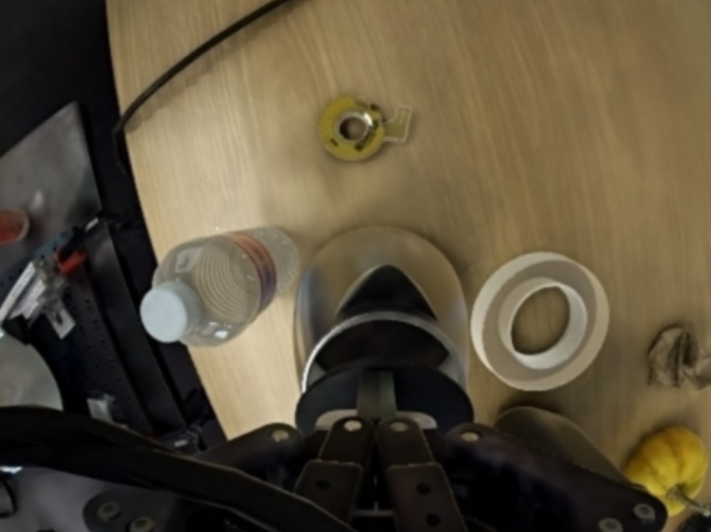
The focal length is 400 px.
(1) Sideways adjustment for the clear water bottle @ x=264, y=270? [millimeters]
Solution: About 69mm to the left.
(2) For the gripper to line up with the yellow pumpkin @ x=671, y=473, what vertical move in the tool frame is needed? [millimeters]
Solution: Roughly 200mm down.
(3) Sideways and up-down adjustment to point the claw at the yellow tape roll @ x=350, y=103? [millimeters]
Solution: Slide 23mm to the left and 159mm up.
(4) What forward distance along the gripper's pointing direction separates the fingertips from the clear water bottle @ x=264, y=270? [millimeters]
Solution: Roughly 99mm.
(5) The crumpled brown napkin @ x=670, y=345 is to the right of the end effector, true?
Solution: yes
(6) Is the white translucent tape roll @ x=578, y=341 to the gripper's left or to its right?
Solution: Right for the white translucent tape roll @ x=578, y=341.
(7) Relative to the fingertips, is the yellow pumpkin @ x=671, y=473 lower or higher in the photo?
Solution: The yellow pumpkin @ x=671, y=473 is lower in the photo.
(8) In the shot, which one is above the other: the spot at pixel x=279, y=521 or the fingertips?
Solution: In the shot, the fingertips are above the spot at pixel x=279, y=521.
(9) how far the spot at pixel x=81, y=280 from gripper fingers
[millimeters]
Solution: Around 422mm, I'd say.
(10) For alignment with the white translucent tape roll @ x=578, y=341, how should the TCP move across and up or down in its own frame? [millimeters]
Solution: The gripper should go 187mm to the right and 45mm down.
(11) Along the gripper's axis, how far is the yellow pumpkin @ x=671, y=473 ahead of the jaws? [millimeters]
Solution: Roughly 157mm.
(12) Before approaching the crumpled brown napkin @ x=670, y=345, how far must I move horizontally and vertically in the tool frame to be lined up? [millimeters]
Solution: The alignment correction needed for the crumpled brown napkin @ x=670, y=345 in the tool frame is 323mm to the right and 60mm down.
